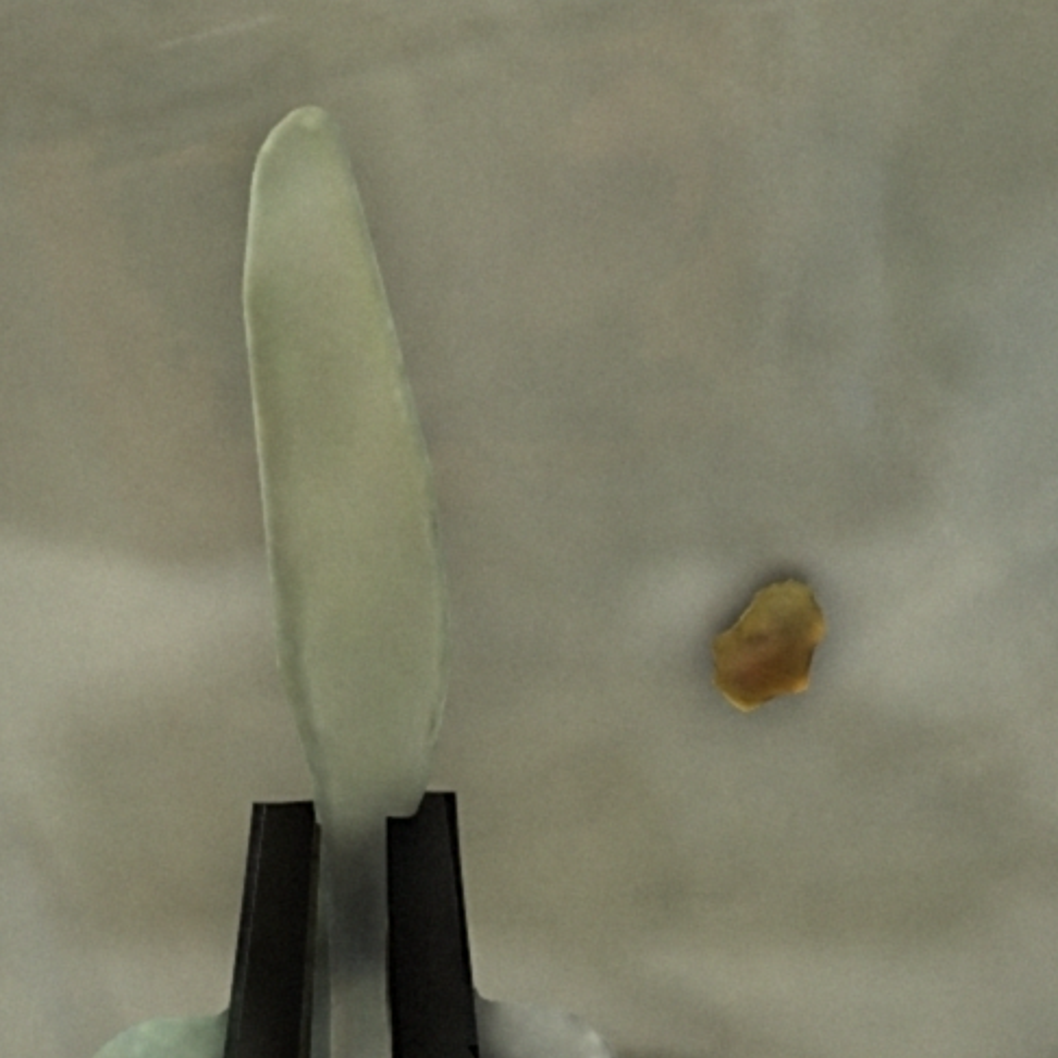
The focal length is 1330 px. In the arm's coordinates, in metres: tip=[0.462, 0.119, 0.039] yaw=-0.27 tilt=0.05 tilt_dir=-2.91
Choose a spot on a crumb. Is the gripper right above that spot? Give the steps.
Crumb: pixel (778, 654)
Spot straight below the gripper: (389, 585)
Offset right in the image: about 0.055 m
Offset up in the image: about -0.007 m
Image right, in the arm's axes = (cos(yaw), sin(yaw)) = (cos(-0.27), sin(-0.27)) = (0.964, -0.267)
Image up, in the arm's axes = (-sin(yaw), cos(yaw)) = (0.267, 0.964)
Move = offset right * image right + offset up * image up = 0.055 * (0.964, -0.267) + (-0.007) * (0.267, 0.964) = (0.051, -0.021) m
Target = tip + move = (0.462, 0.119) + (0.051, -0.021) = (0.513, 0.098) m
Distance to move = sqrt(0.051^2 + (-0.021)^2) = 0.055 m
Lined up (within 0.02 m)? 0.055 >= 0.02, so no
